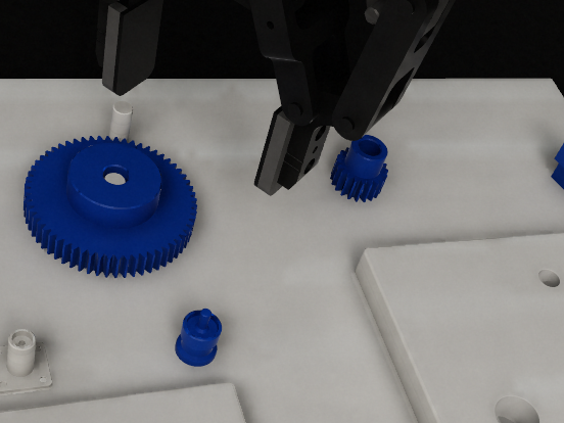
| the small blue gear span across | 22 mm |
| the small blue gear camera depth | 416 mm |
